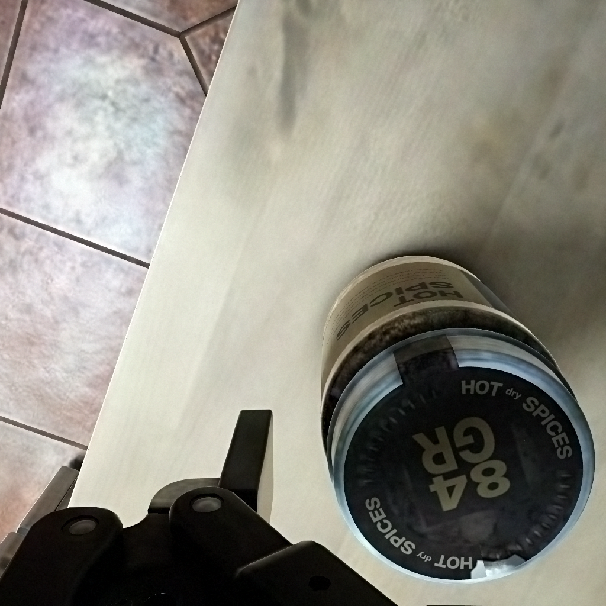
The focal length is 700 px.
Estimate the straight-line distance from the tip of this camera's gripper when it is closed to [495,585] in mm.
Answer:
108

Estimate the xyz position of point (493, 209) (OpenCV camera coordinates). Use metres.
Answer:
(0.057, -0.028, 0.209)

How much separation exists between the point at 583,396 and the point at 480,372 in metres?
0.11

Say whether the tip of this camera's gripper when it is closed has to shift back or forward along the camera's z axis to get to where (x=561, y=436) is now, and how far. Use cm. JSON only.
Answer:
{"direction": "back", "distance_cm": 3.1}

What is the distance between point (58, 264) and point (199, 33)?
440mm

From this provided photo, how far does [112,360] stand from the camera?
1209mm

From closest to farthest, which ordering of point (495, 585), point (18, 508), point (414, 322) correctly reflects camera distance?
point (414, 322) < point (495, 585) < point (18, 508)

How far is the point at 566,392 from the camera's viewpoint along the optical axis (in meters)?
0.13

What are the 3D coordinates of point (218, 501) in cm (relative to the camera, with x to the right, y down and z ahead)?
(-1.4, 3.2, 11.2)

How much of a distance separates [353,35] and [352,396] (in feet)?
0.36

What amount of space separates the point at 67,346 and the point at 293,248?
3.523ft

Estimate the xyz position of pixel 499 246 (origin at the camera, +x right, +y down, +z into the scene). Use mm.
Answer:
(59, -17, 212)

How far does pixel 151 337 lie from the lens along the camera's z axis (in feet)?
0.73

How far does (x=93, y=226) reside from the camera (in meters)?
1.15

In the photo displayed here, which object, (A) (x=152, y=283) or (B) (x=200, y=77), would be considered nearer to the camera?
(A) (x=152, y=283)

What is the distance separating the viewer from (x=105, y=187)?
1130 mm

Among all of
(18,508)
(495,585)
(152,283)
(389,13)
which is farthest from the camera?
(18,508)

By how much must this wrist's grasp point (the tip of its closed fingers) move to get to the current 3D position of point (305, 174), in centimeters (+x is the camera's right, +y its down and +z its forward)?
(-3.2, -6.8, 4.0)

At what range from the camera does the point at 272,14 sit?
7.71 inches

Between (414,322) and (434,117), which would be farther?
(434,117)

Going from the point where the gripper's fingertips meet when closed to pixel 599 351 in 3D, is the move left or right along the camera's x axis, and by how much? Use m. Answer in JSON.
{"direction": "right", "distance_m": 0.060}

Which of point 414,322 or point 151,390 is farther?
point 151,390

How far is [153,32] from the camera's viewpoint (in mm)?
1065

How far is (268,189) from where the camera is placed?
0.21 m

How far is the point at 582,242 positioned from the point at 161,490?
5.84 inches

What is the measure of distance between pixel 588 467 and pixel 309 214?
10.9 cm

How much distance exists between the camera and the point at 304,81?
200mm
